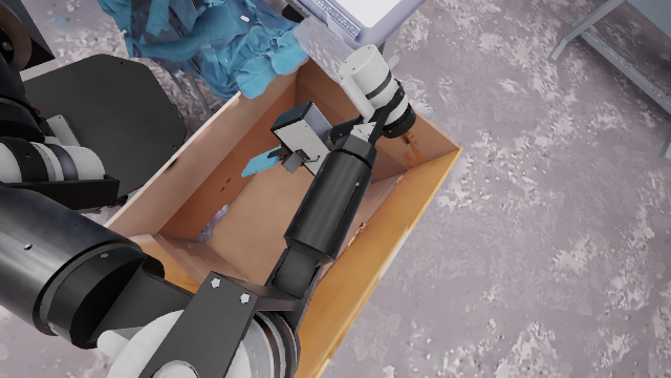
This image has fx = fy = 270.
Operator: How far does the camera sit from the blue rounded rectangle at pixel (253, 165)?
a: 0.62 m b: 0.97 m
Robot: a
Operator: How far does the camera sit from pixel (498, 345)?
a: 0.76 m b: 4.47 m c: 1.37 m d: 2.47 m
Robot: c
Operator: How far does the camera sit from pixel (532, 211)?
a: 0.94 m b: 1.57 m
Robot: b
